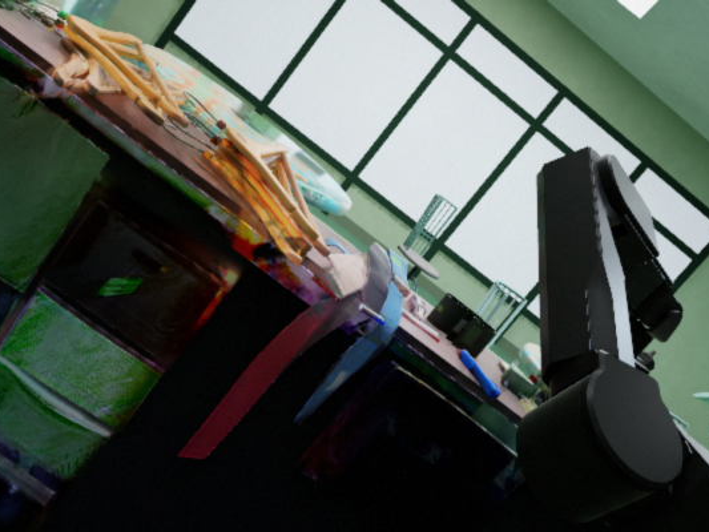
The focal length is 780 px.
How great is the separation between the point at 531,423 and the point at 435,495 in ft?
1.638

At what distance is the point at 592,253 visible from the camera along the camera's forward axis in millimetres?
851

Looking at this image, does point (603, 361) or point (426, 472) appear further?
point (426, 472)

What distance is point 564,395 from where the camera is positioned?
0.735 m

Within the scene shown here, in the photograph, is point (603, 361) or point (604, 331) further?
point (604, 331)

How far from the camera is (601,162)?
0.950m

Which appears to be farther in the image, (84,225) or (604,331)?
(84,225)

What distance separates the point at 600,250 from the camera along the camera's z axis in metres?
0.850

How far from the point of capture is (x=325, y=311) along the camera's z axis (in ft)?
3.679

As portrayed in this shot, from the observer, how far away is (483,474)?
1186 millimetres

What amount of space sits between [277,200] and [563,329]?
1.598 feet

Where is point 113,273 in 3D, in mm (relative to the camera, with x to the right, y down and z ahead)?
(-353, 11, 1148)

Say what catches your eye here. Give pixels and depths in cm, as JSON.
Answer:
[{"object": "hanger", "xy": [139, 99], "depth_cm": 105.2}, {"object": "dark storage box", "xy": [132, 294], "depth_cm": 115.3}, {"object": "green box", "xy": [43, 337], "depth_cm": 117.8}, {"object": "dark red strap", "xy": [325, 319], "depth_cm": 112.4}, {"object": "dark green board", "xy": [4, 136], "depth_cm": 107.5}]

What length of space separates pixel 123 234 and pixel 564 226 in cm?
62.7

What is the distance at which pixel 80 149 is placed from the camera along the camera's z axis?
42.42 inches

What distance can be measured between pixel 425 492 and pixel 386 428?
0.415ft

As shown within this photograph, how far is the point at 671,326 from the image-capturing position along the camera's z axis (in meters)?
1.179

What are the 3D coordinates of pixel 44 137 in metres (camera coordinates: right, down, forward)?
(-0.424, -0.176, 1.074)
